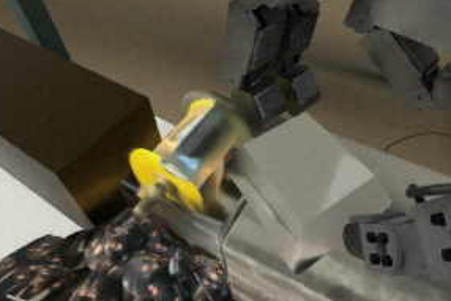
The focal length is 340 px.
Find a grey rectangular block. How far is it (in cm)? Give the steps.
Position in the image: (275, 177)
Opposite edges: (258, 218), (352, 155)
Size in pixels = √((352 − 258)² + (218 − 155)²) = 113 px
True size ≈ 5.7 cm
Depth = focal length × true size / size in pixels = 340 × 5.7 / 113 = 17.2 cm
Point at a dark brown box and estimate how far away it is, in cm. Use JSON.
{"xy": [26, 131], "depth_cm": 24.8}
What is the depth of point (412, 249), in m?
0.112
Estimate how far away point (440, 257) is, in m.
0.091
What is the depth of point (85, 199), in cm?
25.3
